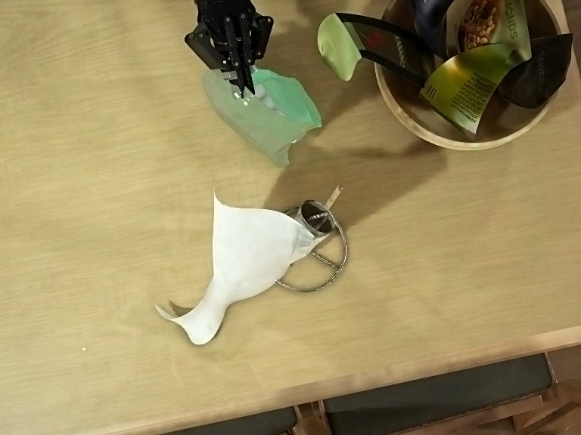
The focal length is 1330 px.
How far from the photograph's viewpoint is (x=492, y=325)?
1.919m

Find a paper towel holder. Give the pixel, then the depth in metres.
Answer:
(301, 291), 1.907 metres

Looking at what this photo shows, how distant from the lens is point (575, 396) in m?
2.139

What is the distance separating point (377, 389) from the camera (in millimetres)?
2229

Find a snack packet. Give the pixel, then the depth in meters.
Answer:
[366,37], 1.768 meters

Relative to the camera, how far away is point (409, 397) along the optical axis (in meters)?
2.230

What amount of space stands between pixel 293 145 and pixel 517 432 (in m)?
0.616

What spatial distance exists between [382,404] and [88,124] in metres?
0.696

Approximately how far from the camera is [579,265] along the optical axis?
1.937 meters

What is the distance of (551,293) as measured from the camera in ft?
6.331

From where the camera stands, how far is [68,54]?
6.377ft

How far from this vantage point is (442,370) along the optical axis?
6.271 ft

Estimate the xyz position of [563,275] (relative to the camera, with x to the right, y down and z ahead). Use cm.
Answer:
(39.6, 8.4, 193.4)

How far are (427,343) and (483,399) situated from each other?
1.215 ft

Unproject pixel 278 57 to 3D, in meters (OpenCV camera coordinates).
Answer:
(-0.018, -0.235, 1.958)

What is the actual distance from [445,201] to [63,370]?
59.9cm
